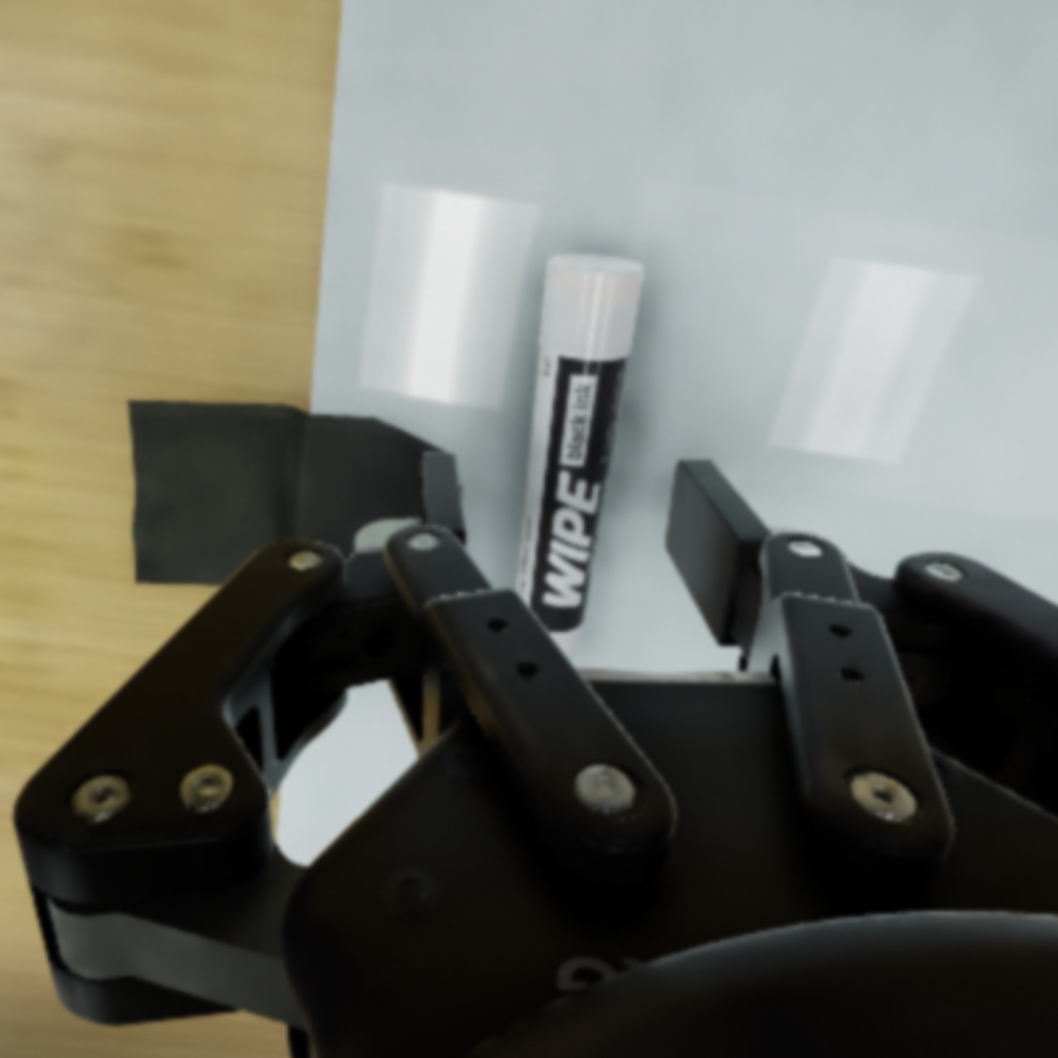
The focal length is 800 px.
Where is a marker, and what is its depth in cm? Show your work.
Position in the image: (554, 582)
Endpoints: (527, 448), (612, 460)
Size in the image = sqrt((612 - 527)^2 + (460 - 448)^2) = 86 px
True size ≈ 1.8 cm
Depth = focal length * true size / size in the image = 800 * 1.8 / 86 = 16.7 cm
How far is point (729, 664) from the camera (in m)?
0.20
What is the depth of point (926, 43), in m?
0.15
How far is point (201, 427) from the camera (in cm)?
18.2
